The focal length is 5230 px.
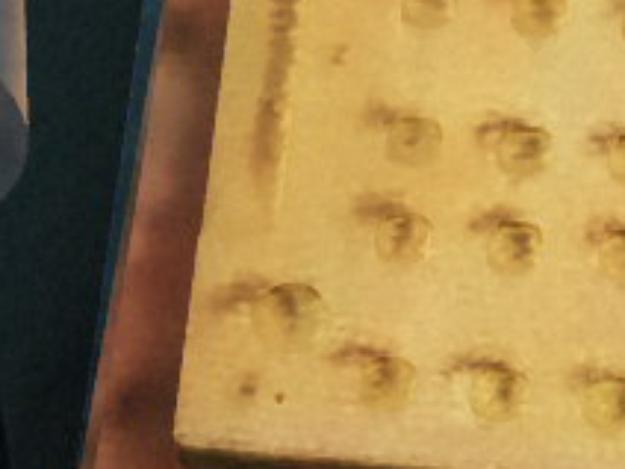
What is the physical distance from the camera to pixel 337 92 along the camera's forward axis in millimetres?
1161

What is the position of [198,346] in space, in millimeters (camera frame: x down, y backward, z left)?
(24, -1115, 24)

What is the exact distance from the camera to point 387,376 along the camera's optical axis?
110.9 cm

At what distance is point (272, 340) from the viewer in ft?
3.67

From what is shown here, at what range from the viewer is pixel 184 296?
1.18 metres

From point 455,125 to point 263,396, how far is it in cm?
8.7

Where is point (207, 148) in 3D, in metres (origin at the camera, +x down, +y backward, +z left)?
(-0.020, -1.207, 0.024)

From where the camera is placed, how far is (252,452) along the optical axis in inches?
43.12

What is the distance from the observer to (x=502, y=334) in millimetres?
1112

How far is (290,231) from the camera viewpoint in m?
1.14

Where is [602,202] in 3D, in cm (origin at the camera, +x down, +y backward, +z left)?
(-0.7, -113.6, -6.3)

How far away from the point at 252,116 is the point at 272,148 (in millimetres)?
11

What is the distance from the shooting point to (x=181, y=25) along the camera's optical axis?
4.047ft

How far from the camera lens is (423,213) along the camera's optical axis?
1.14 meters
